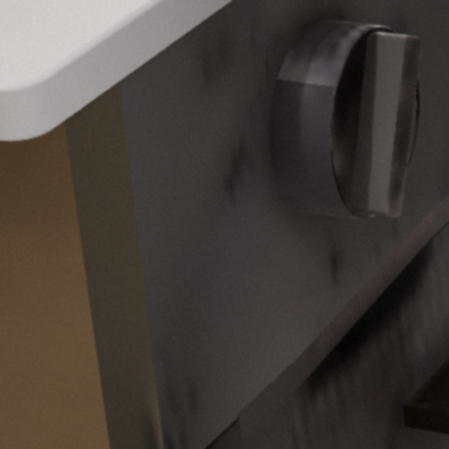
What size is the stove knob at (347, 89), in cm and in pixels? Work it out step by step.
Physical size: about 4.3 cm
Opposite edges: (332, 215), (356, 22)
Size in the image = sqrt((356 - 332)^2 + (215 - 22)^2) = 194 px
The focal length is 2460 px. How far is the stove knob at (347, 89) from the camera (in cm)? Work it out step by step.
Depth = focal length * physical size / size in the image = 2460 * 4.3 / 194 = 54.5 cm
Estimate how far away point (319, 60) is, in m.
0.534
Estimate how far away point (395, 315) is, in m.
0.602
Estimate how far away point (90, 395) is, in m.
0.494
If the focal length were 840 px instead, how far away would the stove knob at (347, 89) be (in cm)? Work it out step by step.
Depth = focal length * physical size / size in the image = 840 * 4.3 / 194 = 18.6 cm
